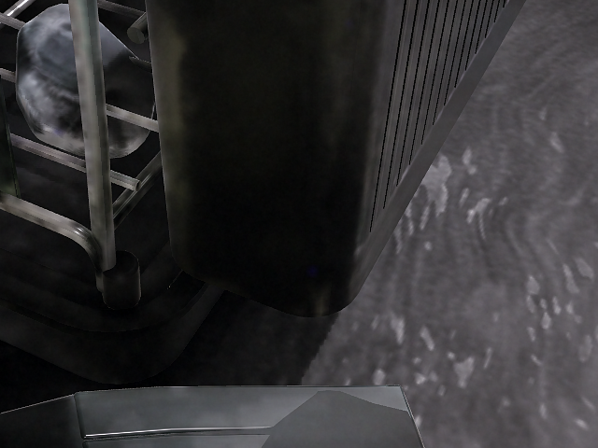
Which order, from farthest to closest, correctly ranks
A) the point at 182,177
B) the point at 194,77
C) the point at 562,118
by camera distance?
the point at 562,118 > the point at 182,177 > the point at 194,77

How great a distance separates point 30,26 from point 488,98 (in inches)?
8.05

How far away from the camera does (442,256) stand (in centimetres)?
35.6

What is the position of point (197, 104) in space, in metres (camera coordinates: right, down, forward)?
(-0.024, -0.028, 0.237)

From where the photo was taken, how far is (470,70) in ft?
1.077

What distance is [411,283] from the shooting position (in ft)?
1.137

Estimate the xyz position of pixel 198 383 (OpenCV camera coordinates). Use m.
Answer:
(-0.031, 0.049, 0.313)

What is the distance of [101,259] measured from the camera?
0.276m

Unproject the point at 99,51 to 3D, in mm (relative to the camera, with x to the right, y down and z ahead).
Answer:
(-44, -38, 225)

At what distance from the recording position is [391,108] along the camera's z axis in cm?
23.9

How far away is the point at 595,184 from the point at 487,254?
2.38 inches

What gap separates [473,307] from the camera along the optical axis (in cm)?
34.0

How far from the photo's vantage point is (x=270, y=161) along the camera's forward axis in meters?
0.239

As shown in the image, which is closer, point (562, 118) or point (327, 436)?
point (327, 436)

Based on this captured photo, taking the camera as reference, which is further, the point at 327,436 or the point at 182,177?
the point at 182,177

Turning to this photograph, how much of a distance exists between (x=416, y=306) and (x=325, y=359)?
0.039 meters

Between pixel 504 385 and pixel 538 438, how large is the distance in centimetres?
2.0

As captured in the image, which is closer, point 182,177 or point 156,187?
point 182,177

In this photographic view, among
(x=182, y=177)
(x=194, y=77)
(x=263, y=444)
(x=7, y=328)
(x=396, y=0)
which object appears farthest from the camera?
(x=7, y=328)

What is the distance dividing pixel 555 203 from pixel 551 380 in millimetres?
82

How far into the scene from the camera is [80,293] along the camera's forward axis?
0.302m

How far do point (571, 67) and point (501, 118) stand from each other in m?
0.051

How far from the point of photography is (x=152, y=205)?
0.347 metres
